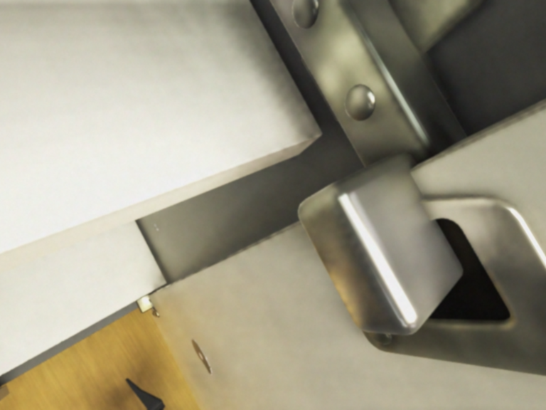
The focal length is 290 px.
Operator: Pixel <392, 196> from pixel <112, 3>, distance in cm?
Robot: 8.7
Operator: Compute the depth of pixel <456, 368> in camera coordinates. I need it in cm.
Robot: 6.5
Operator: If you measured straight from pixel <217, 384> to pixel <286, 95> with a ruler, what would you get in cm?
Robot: 33.1
